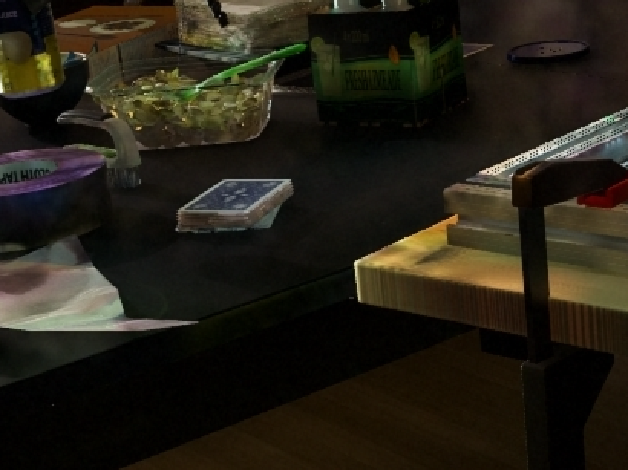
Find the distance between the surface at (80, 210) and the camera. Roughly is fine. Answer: 1.3m
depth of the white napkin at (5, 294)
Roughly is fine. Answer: 1.1m
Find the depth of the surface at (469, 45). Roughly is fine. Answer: 1.9m
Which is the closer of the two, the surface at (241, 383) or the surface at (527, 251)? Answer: The surface at (527, 251)
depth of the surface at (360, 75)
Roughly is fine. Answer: 1.5m
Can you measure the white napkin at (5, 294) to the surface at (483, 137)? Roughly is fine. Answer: 0.5m
